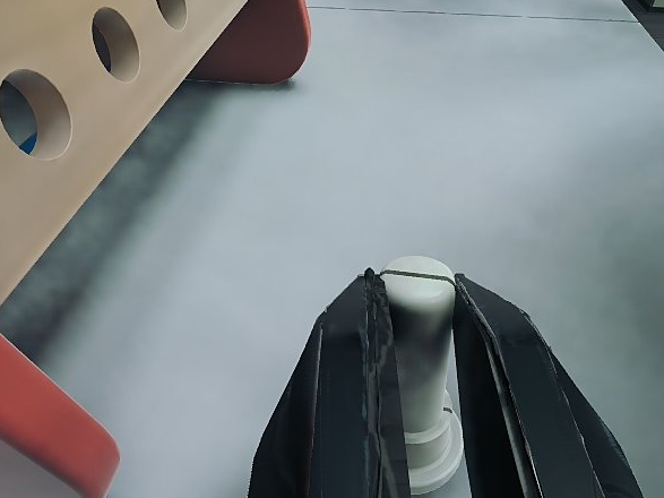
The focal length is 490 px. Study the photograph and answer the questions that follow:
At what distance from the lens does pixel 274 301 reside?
0.577 ft

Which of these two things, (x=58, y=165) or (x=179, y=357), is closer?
(x=58, y=165)

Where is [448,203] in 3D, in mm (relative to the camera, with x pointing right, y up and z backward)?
(51, 20, -211)

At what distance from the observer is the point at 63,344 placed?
6.56 inches

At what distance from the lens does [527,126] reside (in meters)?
0.254

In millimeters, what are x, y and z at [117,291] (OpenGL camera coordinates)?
(-76, -15, -182)

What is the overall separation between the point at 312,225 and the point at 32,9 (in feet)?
0.389

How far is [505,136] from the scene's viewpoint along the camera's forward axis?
247mm

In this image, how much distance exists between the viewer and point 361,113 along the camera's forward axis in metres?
0.267

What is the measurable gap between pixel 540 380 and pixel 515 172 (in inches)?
7.22

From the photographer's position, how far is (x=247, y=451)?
13.8 centimetres

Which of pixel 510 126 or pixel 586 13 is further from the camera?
pixel 586 13

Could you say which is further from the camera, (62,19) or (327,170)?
(327,170)

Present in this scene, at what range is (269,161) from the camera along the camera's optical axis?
237mm

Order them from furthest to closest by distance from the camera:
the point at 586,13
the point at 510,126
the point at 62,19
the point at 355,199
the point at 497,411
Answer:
the point at 586,13 > the point at 510,126 > the point at 355,199 > the point at 62,19 > the point at 497,411

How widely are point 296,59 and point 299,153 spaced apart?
0.069 metres

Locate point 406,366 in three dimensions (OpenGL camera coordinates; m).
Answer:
(0.015, -0.023, -0.097)

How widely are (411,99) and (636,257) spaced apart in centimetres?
14.8

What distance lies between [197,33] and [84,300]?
100mm

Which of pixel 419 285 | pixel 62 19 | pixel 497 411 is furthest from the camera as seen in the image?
pixel 62 19

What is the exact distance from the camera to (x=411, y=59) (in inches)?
12.37

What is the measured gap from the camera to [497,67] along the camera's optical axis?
11.97 inches

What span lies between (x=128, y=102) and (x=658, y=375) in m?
0.175
